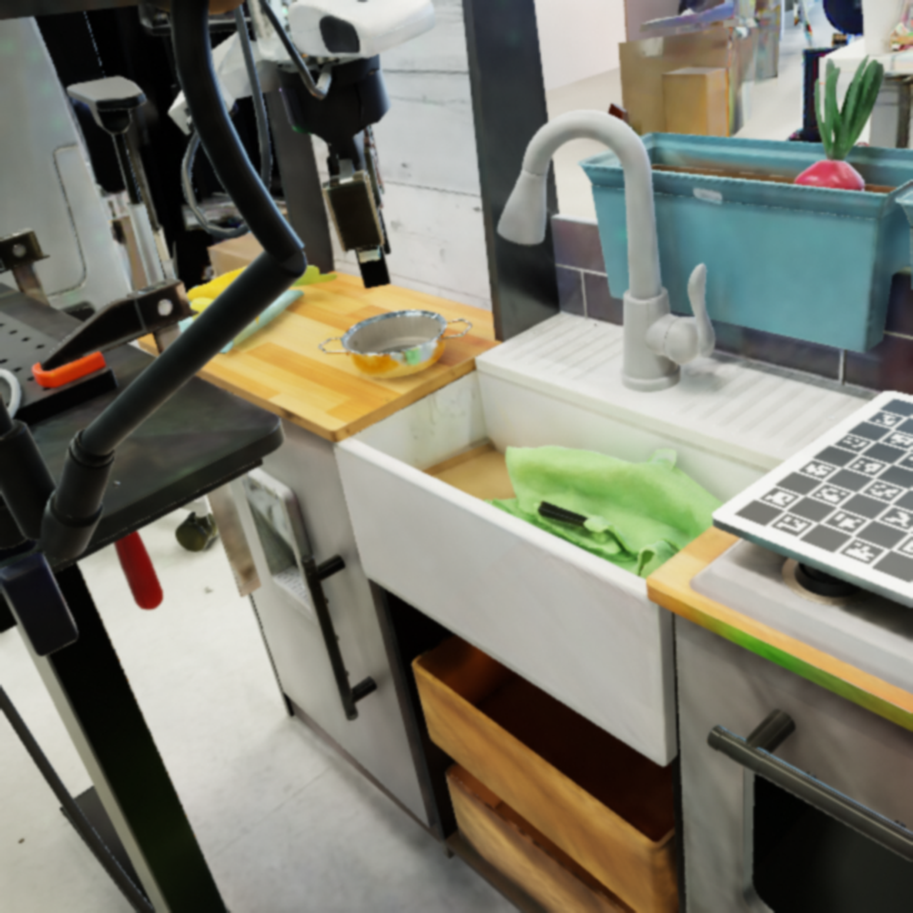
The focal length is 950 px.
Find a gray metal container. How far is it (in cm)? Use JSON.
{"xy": [415, 340], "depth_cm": 92.6}
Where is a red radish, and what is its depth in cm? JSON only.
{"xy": [858, 100], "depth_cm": 65.6}
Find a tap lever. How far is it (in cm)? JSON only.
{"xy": [694, 338], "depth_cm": 72.4}
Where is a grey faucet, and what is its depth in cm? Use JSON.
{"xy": [599, 126], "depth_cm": 68.6}
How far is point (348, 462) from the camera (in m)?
0.802
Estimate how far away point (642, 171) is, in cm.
69.4
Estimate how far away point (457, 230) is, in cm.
95.5
